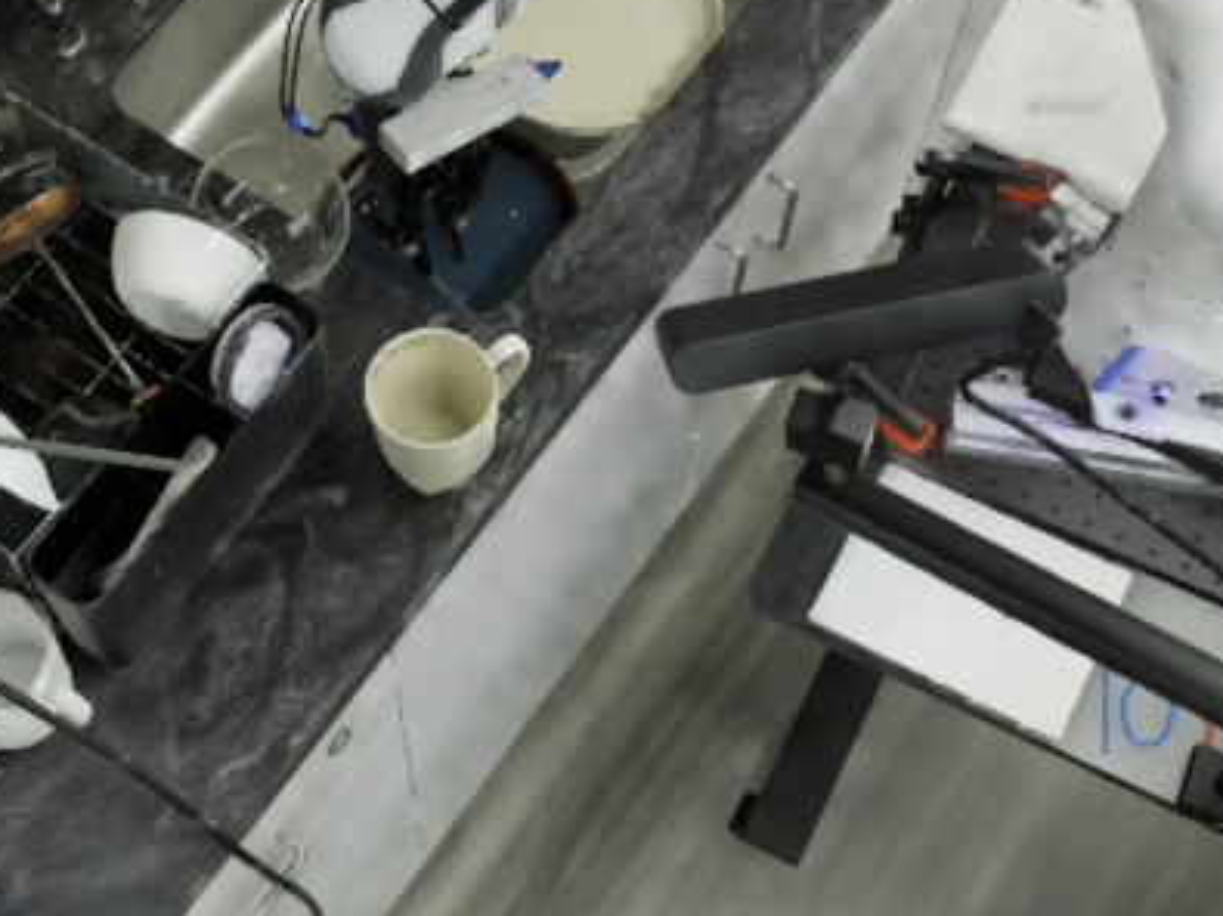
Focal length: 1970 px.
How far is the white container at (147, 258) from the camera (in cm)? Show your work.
Actual size ~ 9.1 cm
Opposite edges: (114, 243), (228, 300)
Size in the image = sqrt((228 - 114)**2 + (300 - 243)**2) = 127 px
Depth = focal length * actual size / size in the image = 1970 * 9.1 / 127 = 141.2 cm
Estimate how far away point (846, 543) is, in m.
1.53
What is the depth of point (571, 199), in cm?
168.0
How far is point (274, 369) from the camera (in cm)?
136.5
